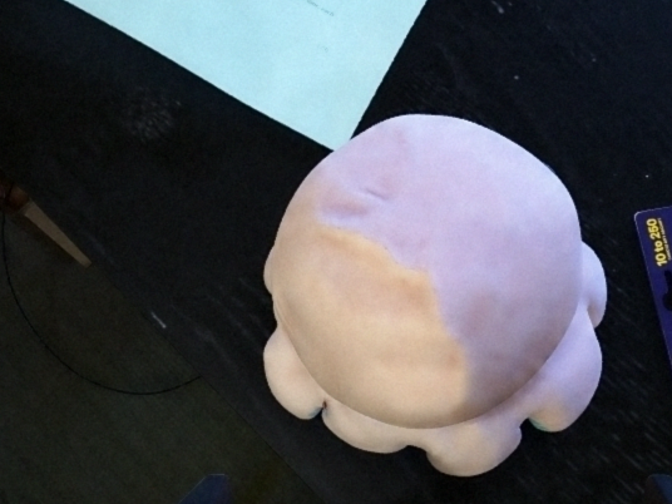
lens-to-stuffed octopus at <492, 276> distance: 215 millimetres.
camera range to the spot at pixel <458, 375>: 216 millimetres.
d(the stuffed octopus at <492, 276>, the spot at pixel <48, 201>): 244 millimetres.
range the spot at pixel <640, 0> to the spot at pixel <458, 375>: 264 millimetres.
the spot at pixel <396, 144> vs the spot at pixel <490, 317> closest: The spot at pixel <490, 317>.
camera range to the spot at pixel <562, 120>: 363 millimetres.
